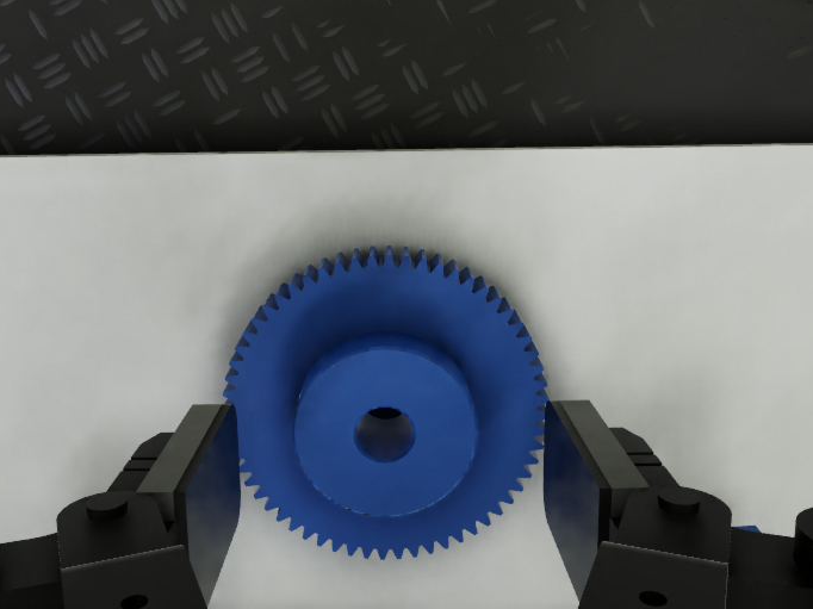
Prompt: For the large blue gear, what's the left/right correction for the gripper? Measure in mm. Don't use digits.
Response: Right eleven millimetres

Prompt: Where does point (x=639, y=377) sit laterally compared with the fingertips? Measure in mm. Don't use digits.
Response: Right fifty millimetres

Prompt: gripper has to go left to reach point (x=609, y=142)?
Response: No

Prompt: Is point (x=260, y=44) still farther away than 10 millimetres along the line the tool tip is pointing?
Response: Yes

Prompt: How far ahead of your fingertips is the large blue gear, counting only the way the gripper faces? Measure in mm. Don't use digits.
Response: Nine millimetres

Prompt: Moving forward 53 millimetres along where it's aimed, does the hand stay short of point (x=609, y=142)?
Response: No

